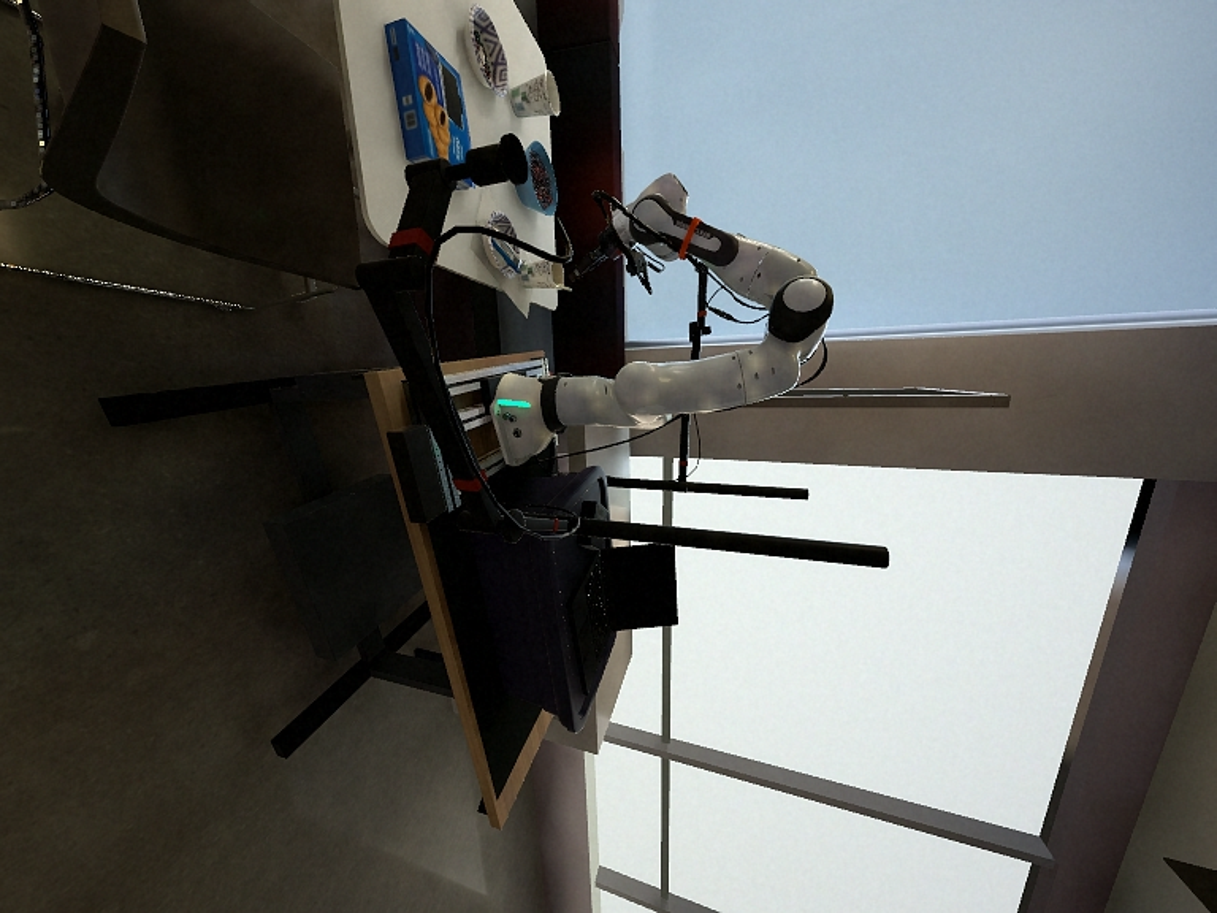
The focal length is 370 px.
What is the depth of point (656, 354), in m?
1.951
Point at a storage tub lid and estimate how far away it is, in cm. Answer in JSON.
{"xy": [569, 561], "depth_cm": 87.1}
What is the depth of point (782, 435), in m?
1.849
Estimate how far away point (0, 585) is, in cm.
72.9
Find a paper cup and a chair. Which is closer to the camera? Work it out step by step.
Paper cup: at (545, 99), depth ≈ 97.6 cm
Chair: at (184, 83), depth ≈ 63.6 cm
Comparison: 63.6 < 97.6
Closer: chair
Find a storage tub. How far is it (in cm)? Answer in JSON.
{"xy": [511, 623], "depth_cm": 87.8}
